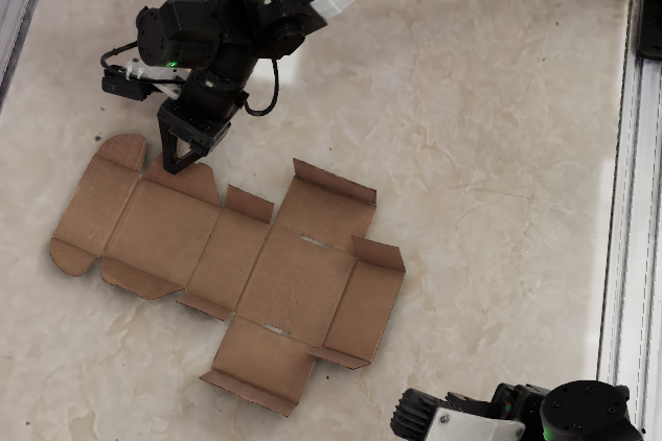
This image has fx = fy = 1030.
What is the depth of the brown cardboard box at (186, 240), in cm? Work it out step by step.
Physical size ≈ 37.4 cm
Opposite edges: (75, 191), (385, 327)
Size in pixels = √((385 - 75)² + (327 - 191)²) = 339 px
Distance = focal length · physical size / size in pixels = 1030 · 37.4 / 339 = 113.6 cm
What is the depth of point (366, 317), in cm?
108.3
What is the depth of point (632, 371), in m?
1.072
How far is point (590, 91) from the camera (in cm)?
119.4
